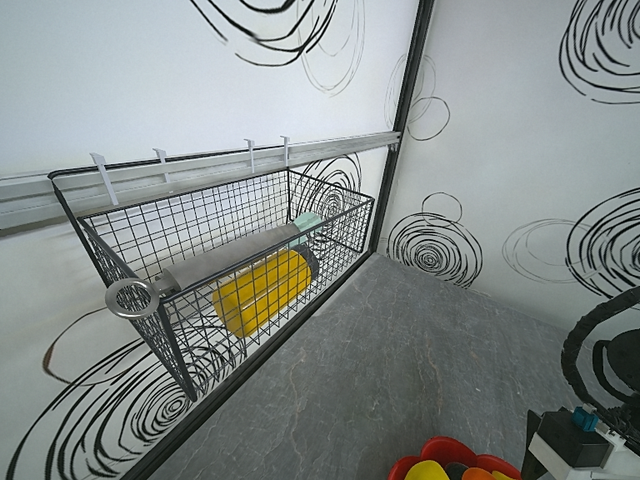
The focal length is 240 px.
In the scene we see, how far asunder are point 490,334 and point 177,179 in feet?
2.479

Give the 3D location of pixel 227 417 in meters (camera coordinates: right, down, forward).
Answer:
(-0.161, 0.309, 0.410)

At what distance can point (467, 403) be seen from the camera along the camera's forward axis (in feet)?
1.500

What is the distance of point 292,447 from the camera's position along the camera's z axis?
381 mm

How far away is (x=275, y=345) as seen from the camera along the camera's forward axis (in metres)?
0.559

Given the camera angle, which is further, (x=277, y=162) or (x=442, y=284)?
(x=442, y=284)

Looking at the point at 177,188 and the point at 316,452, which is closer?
the point at 177,188

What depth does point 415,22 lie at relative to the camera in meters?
0.617

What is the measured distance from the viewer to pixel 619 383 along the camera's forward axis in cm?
51.3

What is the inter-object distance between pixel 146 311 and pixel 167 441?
44.6cm

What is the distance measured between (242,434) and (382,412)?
9.82 inches

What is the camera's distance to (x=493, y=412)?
1.464ft

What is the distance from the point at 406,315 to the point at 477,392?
212 millimetres

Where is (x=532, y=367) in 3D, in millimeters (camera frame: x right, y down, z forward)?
(482, 289, 534)

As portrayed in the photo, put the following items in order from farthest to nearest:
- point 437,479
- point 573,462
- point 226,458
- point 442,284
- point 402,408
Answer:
point 442,284, point 402,408, point 226,458, point 437,479, point 573,462

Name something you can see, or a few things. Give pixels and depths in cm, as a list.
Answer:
- black wire basket (175, 350): 13.6 cm

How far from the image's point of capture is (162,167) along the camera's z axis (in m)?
0.228

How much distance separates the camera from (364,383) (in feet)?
1.563
